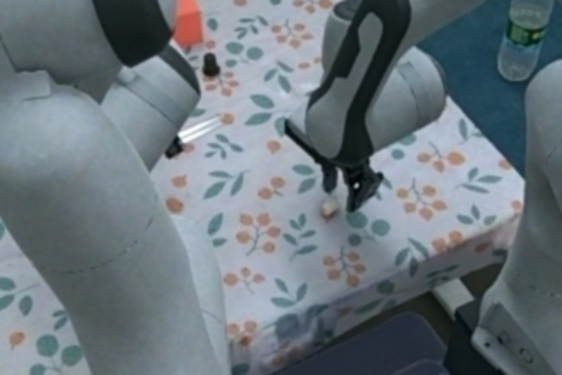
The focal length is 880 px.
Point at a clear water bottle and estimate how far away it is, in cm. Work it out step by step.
Position in the image: (525, 20)
Endpoints: (507, 20), (544, 31)
Size in pixels = √((544 − 507)² + (31 − 20)²) = 39 px
Physical size ≈ 6.3 cm
Distance = focal length × physical size ÷ size in pixels = 880 × 6.3 ÷ 39 = 142.2 cm
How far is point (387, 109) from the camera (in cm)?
101.5
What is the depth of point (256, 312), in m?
1.247
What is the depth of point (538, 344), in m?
1.123
